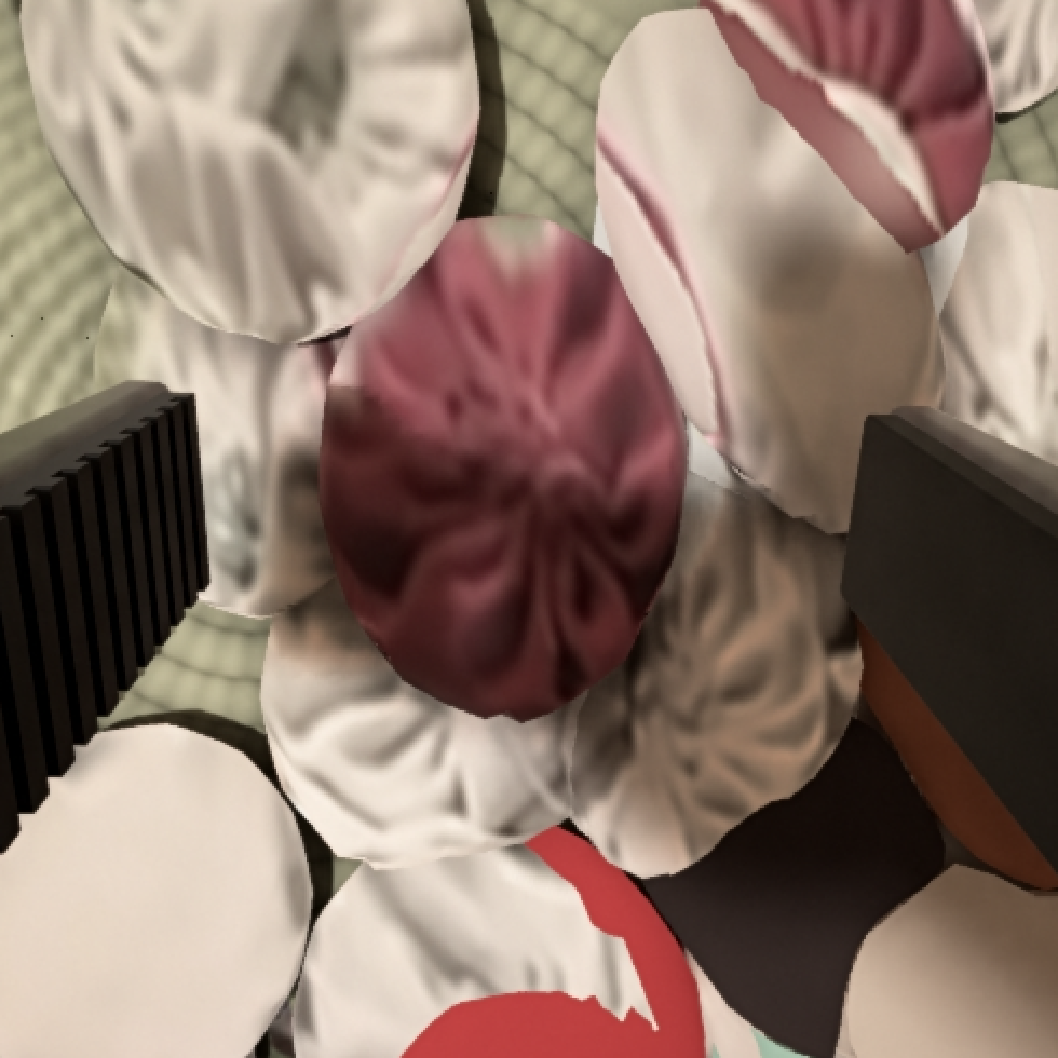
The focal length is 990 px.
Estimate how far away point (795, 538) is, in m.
0.153
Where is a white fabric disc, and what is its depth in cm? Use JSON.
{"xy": [80, 916], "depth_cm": 14.6}
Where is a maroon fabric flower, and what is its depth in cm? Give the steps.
Location: (473, 391)
Opposite edges: (481, 718), (524, 214)
Span in the image = √((524 − 481)² + (718 − 214)²) = 506 px
Actual span ≈ 7.3 cm
Depth = focal length × actual span / span in the image = 990 × 7.3 / 506 = 14.3 cm
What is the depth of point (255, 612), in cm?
15.0
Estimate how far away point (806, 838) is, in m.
0.153
